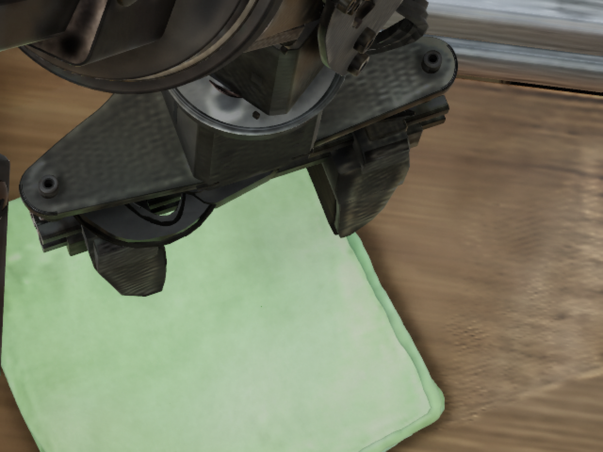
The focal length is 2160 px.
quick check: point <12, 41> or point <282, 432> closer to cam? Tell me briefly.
Should be point <12, 41>.

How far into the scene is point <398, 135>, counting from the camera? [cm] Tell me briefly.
Roughly 49 cm from the viewpoint.

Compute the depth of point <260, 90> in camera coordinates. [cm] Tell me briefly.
I'd estimate 42 cm.

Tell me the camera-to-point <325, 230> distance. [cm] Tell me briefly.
The depth is 58 cm.

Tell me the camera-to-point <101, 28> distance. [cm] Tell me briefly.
Looks like 27 cm.

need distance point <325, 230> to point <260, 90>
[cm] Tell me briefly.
About 16 cm.

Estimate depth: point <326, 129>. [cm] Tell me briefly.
Depth: 48 cm.

